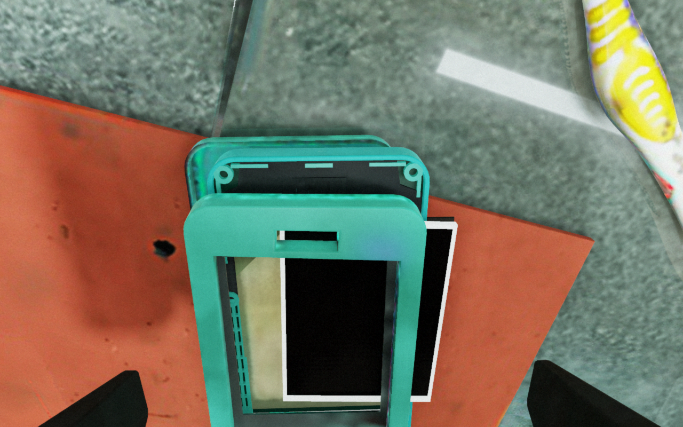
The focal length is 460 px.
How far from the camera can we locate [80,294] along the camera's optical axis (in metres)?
0.130

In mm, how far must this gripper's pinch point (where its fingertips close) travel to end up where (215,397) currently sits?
31

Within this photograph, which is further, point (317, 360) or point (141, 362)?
point (141, 362)

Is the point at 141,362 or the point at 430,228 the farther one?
the point at 141,362

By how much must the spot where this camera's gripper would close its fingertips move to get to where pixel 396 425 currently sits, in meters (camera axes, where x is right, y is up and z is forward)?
(0.015, -0.015, 0.012)

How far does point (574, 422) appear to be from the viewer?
89mm

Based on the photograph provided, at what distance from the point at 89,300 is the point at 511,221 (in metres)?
0.119

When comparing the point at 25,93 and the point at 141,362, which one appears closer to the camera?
the point at 25,93

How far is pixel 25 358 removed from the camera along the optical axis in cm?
13.8

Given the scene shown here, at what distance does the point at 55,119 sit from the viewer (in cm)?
11.1

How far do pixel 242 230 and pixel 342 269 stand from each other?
2.6 centimetres

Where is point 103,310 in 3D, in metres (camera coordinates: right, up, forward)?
(-0.068, -0.028, 0.132)

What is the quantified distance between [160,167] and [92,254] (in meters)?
0.033

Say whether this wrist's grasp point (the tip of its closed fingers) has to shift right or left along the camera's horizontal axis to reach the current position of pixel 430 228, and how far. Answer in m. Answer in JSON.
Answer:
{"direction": "right", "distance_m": 0.021}

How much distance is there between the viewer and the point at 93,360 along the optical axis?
139mm

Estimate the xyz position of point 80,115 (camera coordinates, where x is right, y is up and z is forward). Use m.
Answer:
(-0.062, 0.023, 0.111)

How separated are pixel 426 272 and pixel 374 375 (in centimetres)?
3.3

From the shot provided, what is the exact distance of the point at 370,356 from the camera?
11.9cm

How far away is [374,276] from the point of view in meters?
0.109

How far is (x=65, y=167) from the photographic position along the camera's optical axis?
0.379 ft

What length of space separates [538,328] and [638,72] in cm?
7.6

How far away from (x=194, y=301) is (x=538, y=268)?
0.306ft

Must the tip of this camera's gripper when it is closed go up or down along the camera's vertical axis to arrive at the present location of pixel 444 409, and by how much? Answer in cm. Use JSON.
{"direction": "down", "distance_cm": 2.4}

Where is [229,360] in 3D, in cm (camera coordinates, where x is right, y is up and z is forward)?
(-2.7, -3.6, 11.3)

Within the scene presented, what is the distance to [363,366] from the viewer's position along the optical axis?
0.395 ft
